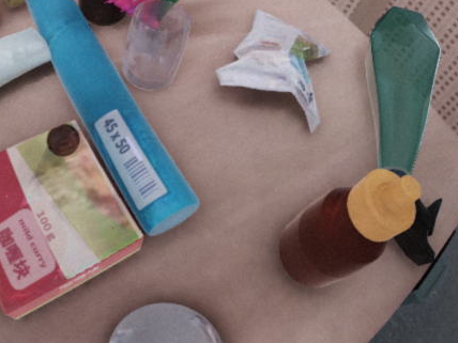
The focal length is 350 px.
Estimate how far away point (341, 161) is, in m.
0.34
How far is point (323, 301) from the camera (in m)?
0.24
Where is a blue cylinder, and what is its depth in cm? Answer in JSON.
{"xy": [108, 113], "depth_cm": 23.8}
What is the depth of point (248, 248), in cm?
25.6
